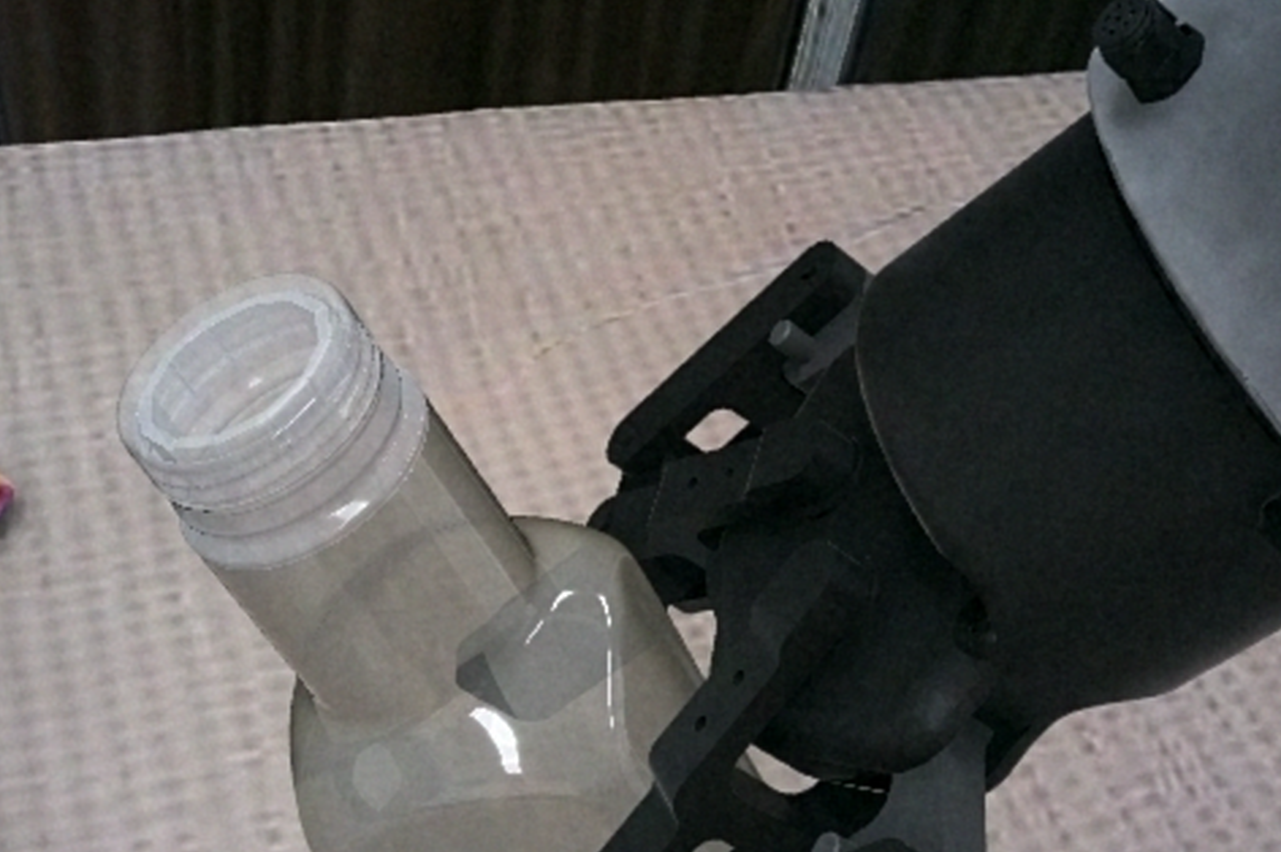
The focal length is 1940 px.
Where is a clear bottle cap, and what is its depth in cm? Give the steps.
Pixel: (194, 373)
Edge pixels: (143, 469), (355, 314)
Span in pixels = √((355 − 143)² + (469 − 314)²) = 263 px
Actual span ≈ 3.5 cm
Distance from the camera = focal length × actual span / span in pixels = 1940 × 3.5 / 263 = 25.8 cm
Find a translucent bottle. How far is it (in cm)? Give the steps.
Pixel: (479, 690)
Edge pixels: (290, 753), (598, 529)
Span in pixels = √((598 − 290)² + (753 − 529)²) = 381 px
Actual span ≈ 6.1 cm
Distance from the camera = focal length × actual span / span in pixels = 1940 × 6.1 / 381 = 31.1 cm
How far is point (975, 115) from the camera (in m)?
0.809
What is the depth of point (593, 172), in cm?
74.1
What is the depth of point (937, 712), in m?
0.263
